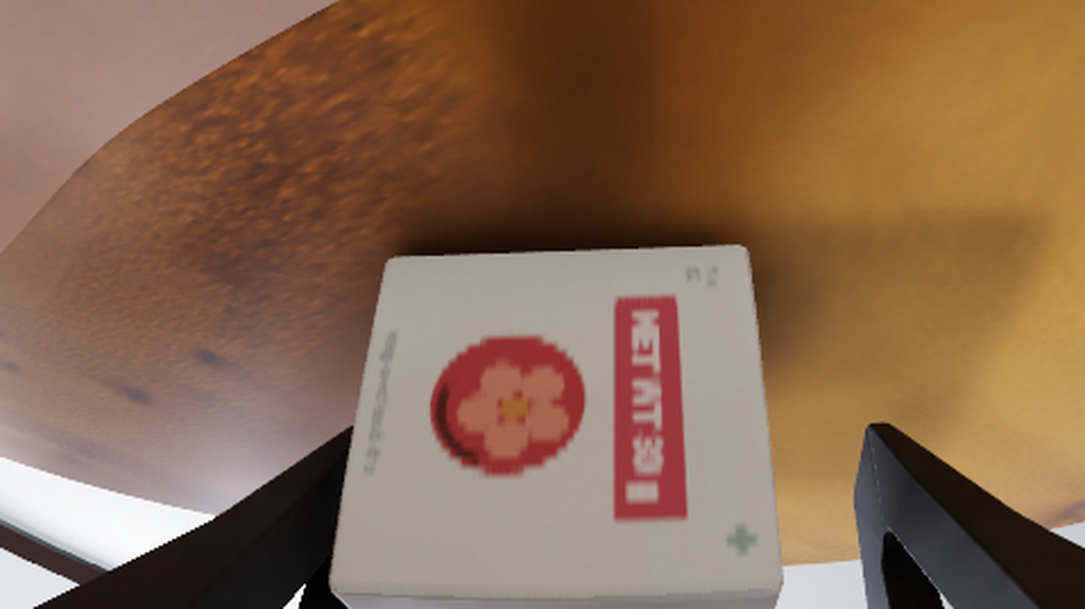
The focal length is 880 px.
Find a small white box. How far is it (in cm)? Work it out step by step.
Position in the image: (497, 419)
Opposite edges: (344, 478), (771, 463)
Size in pixels = sqrt((771 - 344)^2 + (478 - 463)^2) = 427 px
Actual size: about 4.4 cm
Depth = focal length * actual size / size in pixels = 880 * 4.4 / 427 = 9.1 cm
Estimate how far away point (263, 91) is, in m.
0.09
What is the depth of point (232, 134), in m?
0.09
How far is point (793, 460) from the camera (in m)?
0.15
